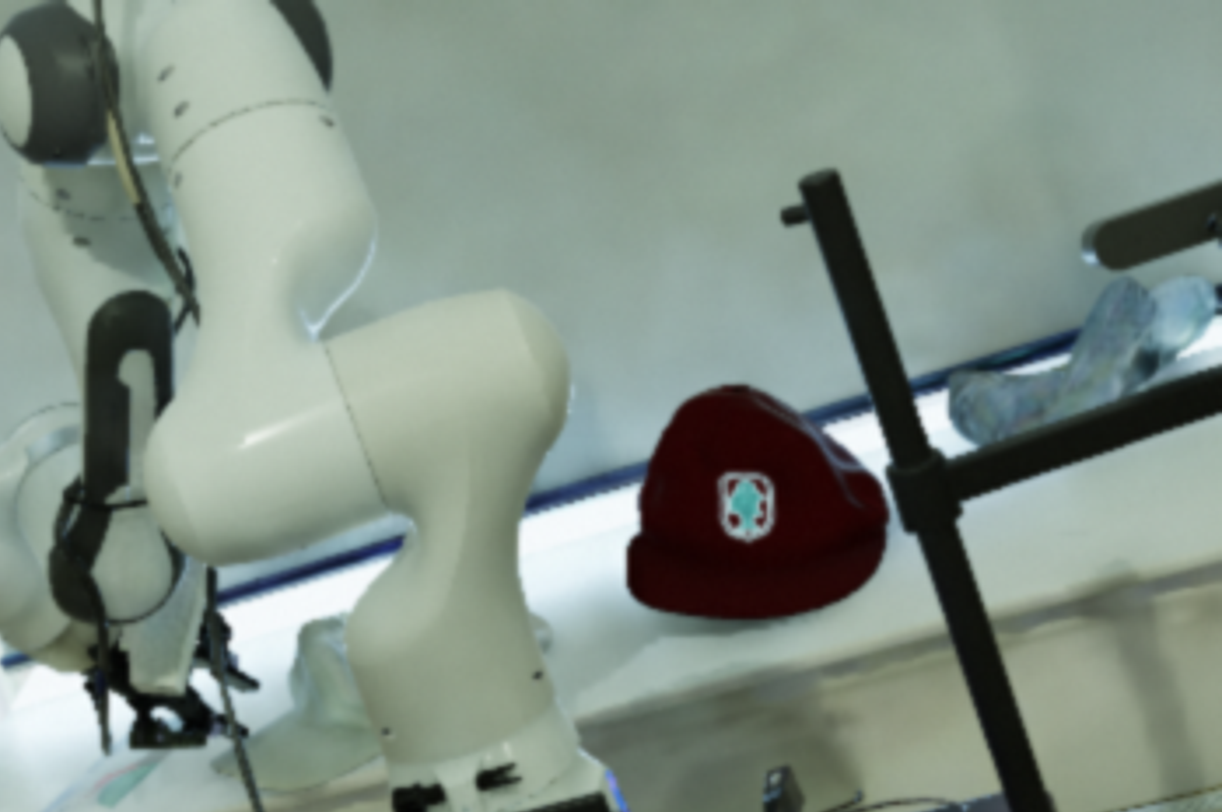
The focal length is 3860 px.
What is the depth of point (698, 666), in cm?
275.2
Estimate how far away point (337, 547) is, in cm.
315.4
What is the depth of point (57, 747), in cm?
312.3
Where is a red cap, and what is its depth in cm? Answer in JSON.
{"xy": [800, 544], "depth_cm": 281.5}
